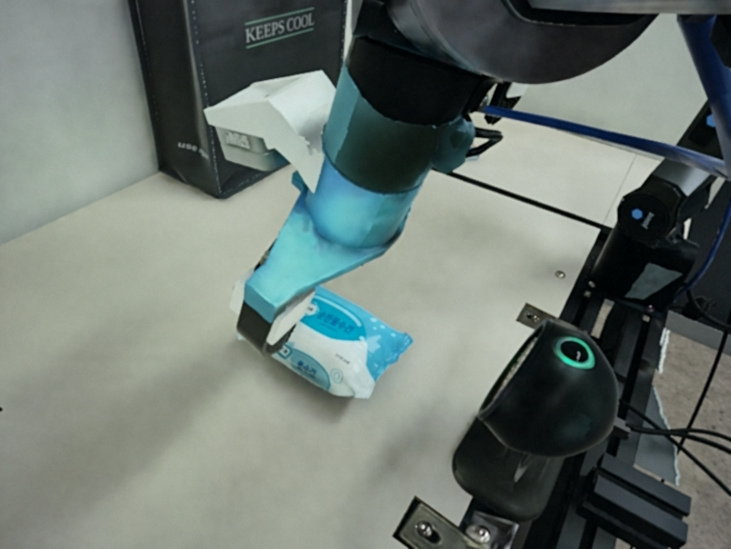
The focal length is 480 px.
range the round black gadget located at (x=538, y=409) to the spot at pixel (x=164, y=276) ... 44 cm
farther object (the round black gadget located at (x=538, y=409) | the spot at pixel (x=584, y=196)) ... The spot at pixel (x=584, y=196)
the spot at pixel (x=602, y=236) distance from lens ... 70 cm
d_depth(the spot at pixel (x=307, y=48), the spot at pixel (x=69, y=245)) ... 12 cm
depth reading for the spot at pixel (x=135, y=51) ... 62 cm
